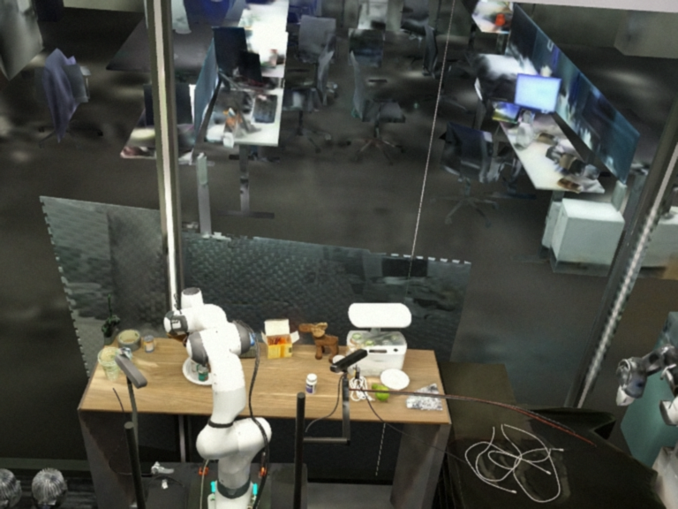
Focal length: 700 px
In camera coordinates, the brown plush moose seen at x=316, y=336 has a depth of 309 cm.
The spot at pixel x=7, y=508 has a depth from the camera of 304 cm.
The range from the camera to the duct tape roll seen at x=137, y=336 is 315 cm.
